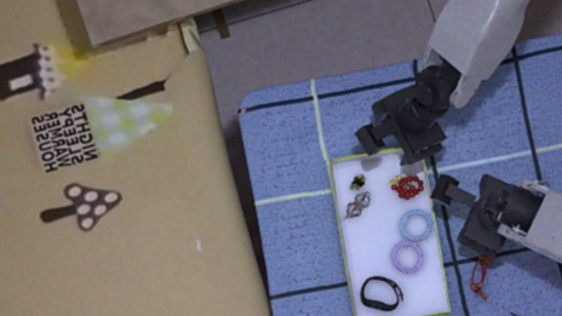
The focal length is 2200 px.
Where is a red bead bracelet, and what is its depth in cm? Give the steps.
Position in the image: (408, 195)
Endpoints: (397, 192), (418, 176)
Size in the image = √((418 - 397)² + (192 - 176)²) = 26 px
Actual size ≈ 4.5 cm
Depth = focal length × actual size / size in the image = 2200 × 4.5 / 26 = 380.8 cm
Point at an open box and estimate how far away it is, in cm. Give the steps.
Position in the image: (382, 216)
Endpoints: (341, 244), (436, 228)
Size in the image = √((436 - 341)² + (244 - 228)²) = 96 px
Actual size ≈ 15.8 cm
Depth = focal length × actual size / size in the image = 2200 × 15.8 / 96 = 362.1 cm
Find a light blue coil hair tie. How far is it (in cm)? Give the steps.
Position in the image: (409, 237)
Endpoints: (399, 225), (432, 225)
Size in the image = 432 - 399 = 33 px
Actual size ≈ 5.3 cm
Depth = focal length × actual size / size in the image = 2200 × 5.3 / 33 = 353.3 cm
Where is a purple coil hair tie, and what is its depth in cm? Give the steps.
Position in the image: (422, 257)
Endpoints: (395, 244), (419, 268)
Size in the image = √((419 - 395)² + (268 - 244)²) = 34 px
Actual size ≈ 5.6 cm
Depth = focal length × actual size / size in the image = 2200 × 5.6 / 34 = 362.4 cm
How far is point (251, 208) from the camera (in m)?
4.126
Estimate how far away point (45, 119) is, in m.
3.749
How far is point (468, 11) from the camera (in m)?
3.284
